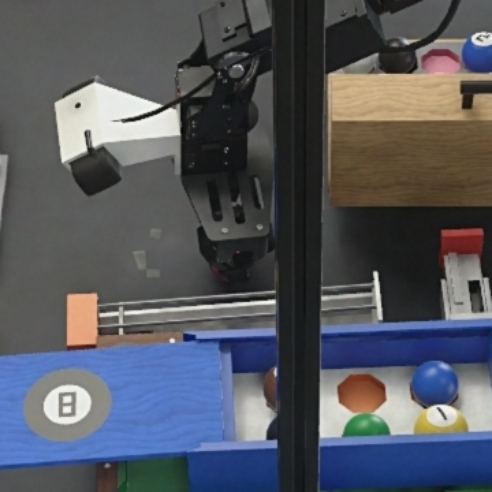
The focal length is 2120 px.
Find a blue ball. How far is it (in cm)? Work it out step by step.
Location: (435, 388)
Edges: (411, 384), (459, 384)
Apparent span = 459 − 411 = 48 px
True span ≈ 3.0 cm
Distance = focal length × true span ÷ apparent span = 2120 × 3.0 ÷ 48 = 132.5 cm
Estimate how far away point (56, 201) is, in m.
1.650
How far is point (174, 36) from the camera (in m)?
1.757
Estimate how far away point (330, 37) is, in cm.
134.6
